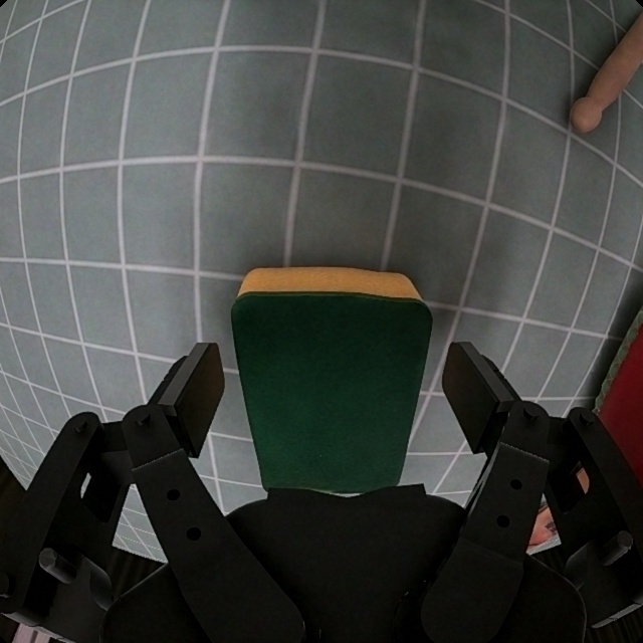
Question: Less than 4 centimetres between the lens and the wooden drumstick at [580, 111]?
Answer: No.

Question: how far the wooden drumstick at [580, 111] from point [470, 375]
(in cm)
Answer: Around 12.2 centimetres.

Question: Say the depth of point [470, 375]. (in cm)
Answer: Around 9.0 centimetres.

